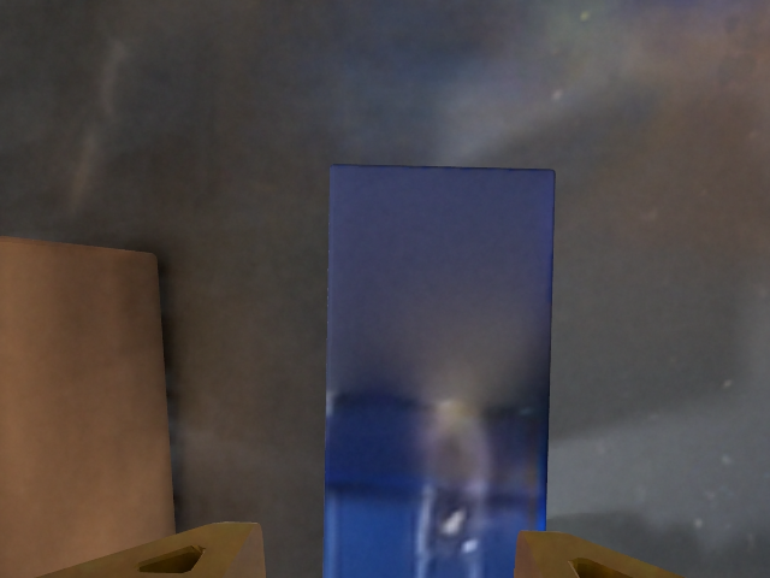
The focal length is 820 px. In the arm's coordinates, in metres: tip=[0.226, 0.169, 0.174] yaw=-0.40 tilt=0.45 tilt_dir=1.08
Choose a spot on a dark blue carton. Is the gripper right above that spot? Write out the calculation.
Dark blue carton: pixel (451, 497)
Where the gripper would land: (380, 415)
Error right in the picture: about 0.017 m
Error up in the picture: about -0.019 m
Picture right, in the arm's axes = (cos(yaw), sin(yaw)) = (cos(-0.40), sin(-0.40)) = (0.921, -0.389)
Picture up, in the arm's axes = (-sin(yaw), cos(yaw)) = (0.389, 0.921)
Move = error right * picture right + error up * picture up = 0.017 * (0.921, -0.389) + (-0.019) * (0.389, 0.921) = (0.008, -0.024) m
New position = tip + move = (0.226, 0.169) + (0.008, -0.024) = (0.234, 0.145) m
Length of the move = sqrt(0.008^2 + (-0.024)^2) = 0.025 m
Lined up (within 0.02 m)? 0.025 >= 0.02, so no
